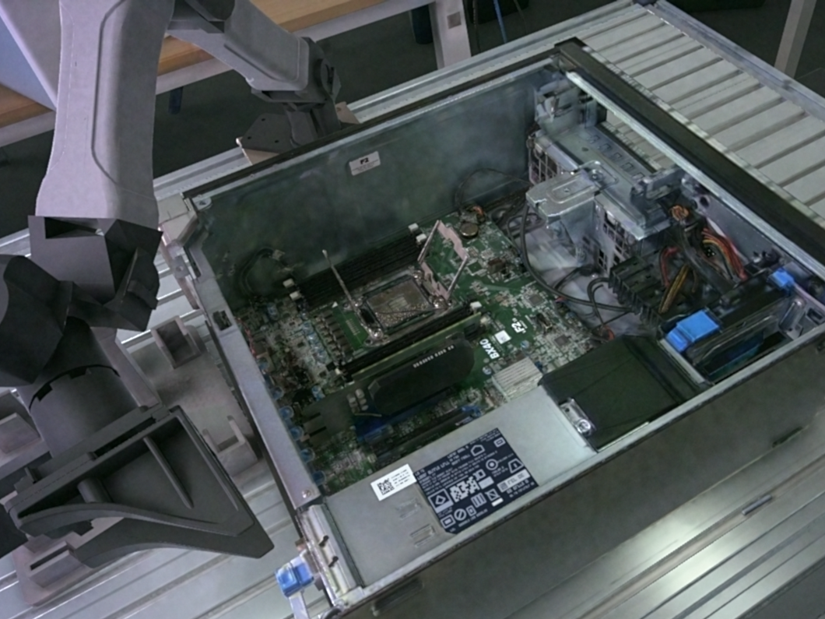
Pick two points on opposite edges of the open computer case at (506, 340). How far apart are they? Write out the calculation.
Actual span ≈ 45.6 cm
Endpoints: (256, 439), (820, 216)
Apparent span = √((820 - 256)² + (439 - 216)²) = 606 px
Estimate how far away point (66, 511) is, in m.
0.399
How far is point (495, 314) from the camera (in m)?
0.738
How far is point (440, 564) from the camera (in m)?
0.432
